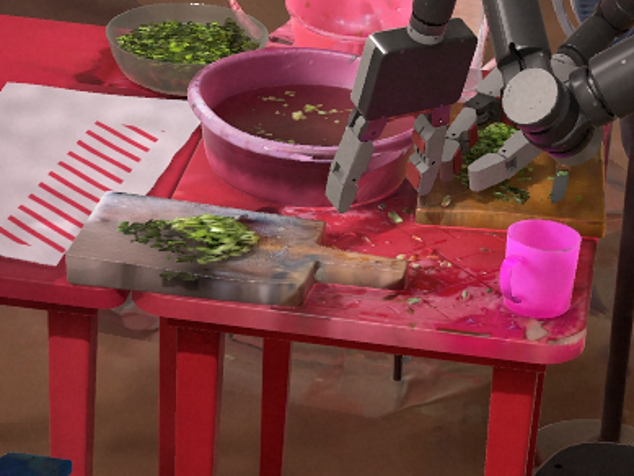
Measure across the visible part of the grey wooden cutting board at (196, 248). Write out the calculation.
True size ≈ 42.7 cm
Opposite edges: (77, 235), (409, 273)
Size in the image = √((409 − 77)² + (273 − 235)²) = 334 px
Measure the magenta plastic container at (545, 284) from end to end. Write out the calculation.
True size ≈ 13.0 cm
Opposite edges: (530, 317), (546, 220)
Size in the image = √((546 − 530)² + (317 − 220)²) = 98 px
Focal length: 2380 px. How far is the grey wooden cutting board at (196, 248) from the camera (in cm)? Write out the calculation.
Distance = focal length × true size / size in the image = 2380 × 42.7 / 334 = 304.3 cm
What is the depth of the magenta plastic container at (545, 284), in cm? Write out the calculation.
Distance = focal length × true size / size in the image = 2380 × 13.0 / 98 = 315.7 cm
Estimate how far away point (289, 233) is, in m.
3.108
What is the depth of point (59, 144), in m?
3.363
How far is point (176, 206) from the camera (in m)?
3.156
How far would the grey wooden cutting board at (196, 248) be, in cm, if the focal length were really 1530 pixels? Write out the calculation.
Distance = focal length × true size / size in the image = 1530 × 42.7 / 334 = 195.6 cm
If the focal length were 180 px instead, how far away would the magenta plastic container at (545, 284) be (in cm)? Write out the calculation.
Distance = focal length × true size / size in the image = 180 × 13.0 / 98 = 23.9 cm
